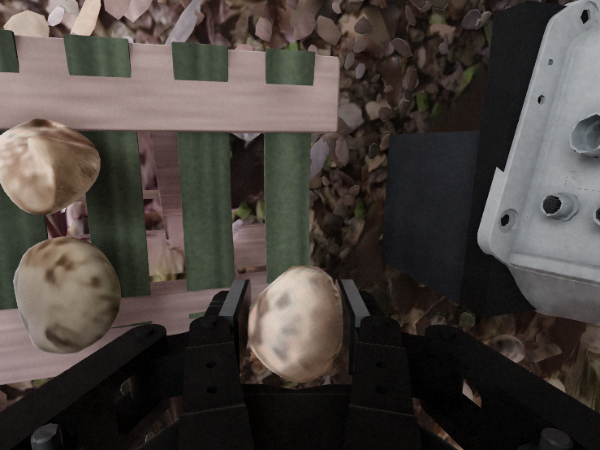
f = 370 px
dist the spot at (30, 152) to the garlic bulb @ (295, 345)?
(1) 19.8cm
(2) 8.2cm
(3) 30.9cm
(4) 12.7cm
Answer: (4) 12.7cm
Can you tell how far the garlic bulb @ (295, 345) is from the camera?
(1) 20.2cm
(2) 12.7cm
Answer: (2) 12.7cm
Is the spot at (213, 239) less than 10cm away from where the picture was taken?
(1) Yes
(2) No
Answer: (2) No
